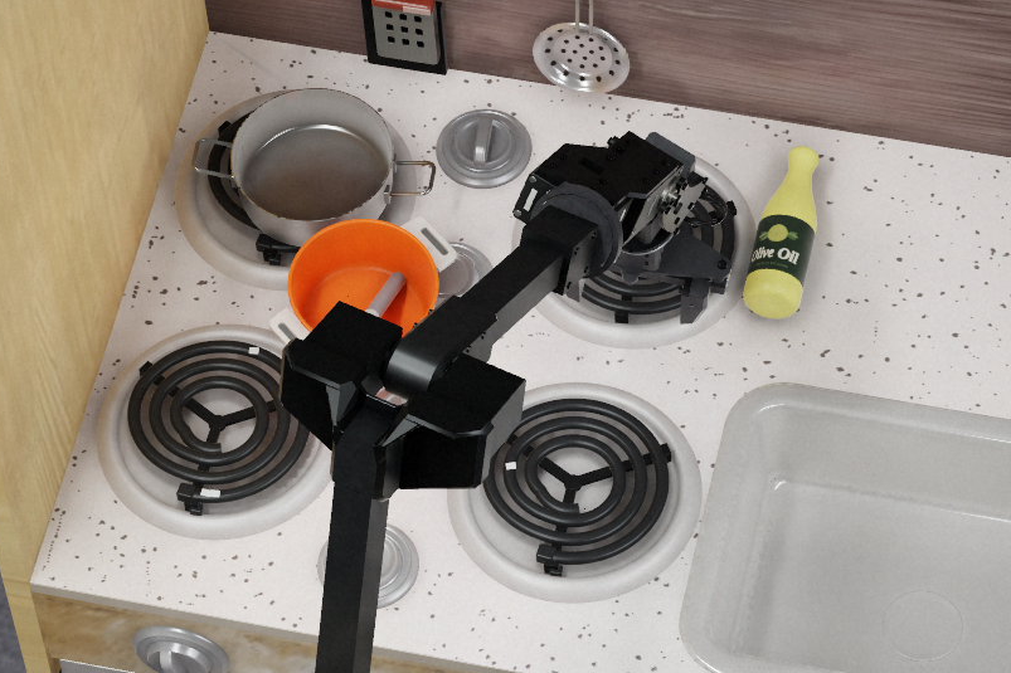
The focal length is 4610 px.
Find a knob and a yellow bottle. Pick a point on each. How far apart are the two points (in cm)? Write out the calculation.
Knob: at (502, 149), depth ≈ 267.1 cm
Yellow bottle: at (787, 273), depth ≈ 257.9 cm
Gap in the image plane ≈ 17.2 cm
Depth gap = 267.1 − 257.9 = 9.2 cm
Total distance = √(gap in the image plane² + depth gap²) = √(17.2² + 9.2²) = 19.5 cm
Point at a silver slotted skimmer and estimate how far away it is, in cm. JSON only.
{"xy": [598, 67], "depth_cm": 266.4}
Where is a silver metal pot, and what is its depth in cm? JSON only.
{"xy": [322, 160], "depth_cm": 266.1}
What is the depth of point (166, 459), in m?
2.555
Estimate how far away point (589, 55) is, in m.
2.659
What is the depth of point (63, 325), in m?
2.517
